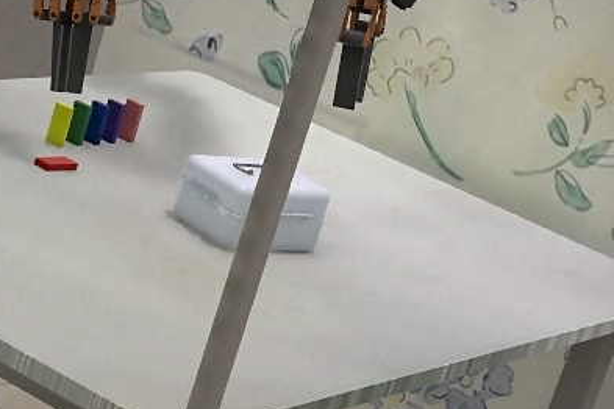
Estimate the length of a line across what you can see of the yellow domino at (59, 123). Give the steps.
True size ≈ 4.2 cm
Edges: (53, 144), (65, 104)
Apparent size = sqrt((65 - 53)^2 + (144 - 104)^2) = 42 px
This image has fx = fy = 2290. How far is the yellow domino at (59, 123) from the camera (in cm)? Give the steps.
Depth = focal length * true size / apparent size = 2290 * 4.2 / 42 = 229.0 cm
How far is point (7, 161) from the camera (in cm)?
219.8
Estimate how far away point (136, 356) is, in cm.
179.7
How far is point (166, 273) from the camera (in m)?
2.01
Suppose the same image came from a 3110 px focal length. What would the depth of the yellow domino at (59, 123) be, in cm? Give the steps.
Depth = focal length * true size / apparent size = 3110 * 4.2 / 42 = 311.0 cm
